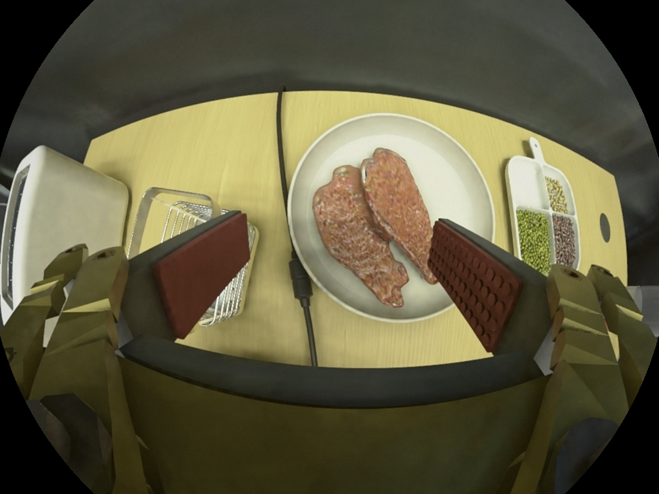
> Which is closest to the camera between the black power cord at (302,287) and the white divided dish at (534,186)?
The black power cord is closer to the camera.
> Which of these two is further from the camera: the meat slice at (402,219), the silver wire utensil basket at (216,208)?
That's the meat slice.
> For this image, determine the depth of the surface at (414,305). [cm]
21.3 cm.
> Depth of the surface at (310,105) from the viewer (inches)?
Close to 10.0 in.
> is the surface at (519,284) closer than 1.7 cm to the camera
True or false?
False.
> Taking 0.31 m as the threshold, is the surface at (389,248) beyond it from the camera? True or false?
False.
